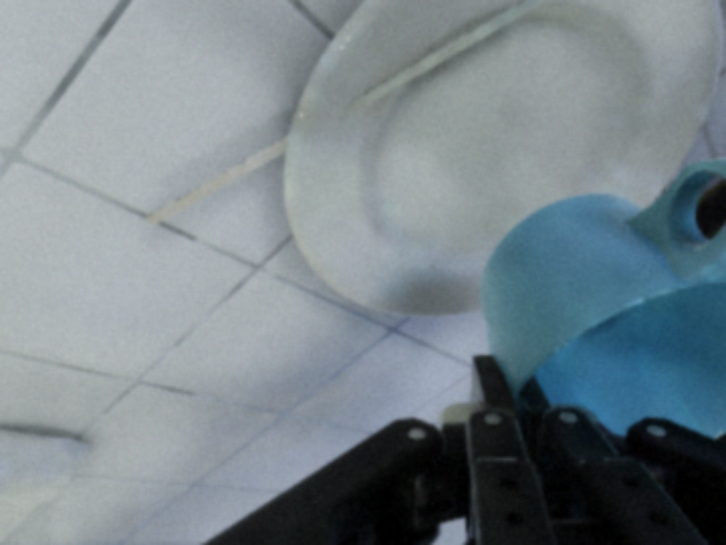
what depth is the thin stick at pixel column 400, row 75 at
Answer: 8.0 inches
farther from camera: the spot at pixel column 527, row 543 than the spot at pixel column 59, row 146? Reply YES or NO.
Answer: NO
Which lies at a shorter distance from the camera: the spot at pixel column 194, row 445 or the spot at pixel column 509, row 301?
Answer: The spot at pixel column 509, row 301
